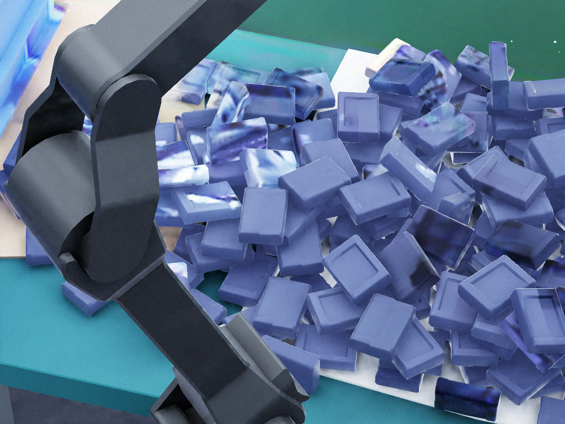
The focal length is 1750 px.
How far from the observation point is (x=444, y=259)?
131.4 cm

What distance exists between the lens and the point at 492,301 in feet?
4.12

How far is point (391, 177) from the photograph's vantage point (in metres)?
1.36

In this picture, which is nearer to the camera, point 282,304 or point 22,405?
point 282,304

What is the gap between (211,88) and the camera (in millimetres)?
1506

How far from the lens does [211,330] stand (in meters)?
1.04

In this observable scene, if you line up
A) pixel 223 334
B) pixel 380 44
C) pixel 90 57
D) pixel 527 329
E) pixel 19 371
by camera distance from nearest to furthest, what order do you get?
pixel 90 57 → pixel 223 334 → pixel 527 329 → pixel 19 371 → pixel 380 44

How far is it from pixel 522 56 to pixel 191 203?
0.38 meters

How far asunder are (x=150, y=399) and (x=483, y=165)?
33.1cm

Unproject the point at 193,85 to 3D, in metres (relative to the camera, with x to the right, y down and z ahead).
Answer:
(-0.076, -0.109, 1.502)

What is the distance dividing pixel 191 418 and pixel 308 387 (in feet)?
0.45

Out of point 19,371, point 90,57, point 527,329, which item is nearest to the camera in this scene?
point 90,57

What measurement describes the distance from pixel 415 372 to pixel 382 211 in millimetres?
137

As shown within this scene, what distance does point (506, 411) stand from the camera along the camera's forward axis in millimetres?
1288

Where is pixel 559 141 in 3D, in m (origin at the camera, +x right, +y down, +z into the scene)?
(0.217, -0.055, 1.368)

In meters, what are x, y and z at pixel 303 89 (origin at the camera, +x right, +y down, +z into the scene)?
(0.017, -0.102, 1.464)

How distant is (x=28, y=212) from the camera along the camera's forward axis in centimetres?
91.7

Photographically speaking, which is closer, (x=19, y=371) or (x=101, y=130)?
(x=101, y=130)

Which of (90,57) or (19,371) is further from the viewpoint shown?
(19,371)

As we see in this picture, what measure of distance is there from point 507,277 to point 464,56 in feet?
0.91

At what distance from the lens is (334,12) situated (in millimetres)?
1600

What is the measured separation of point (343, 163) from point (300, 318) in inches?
5.65

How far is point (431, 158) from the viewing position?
4.617ft
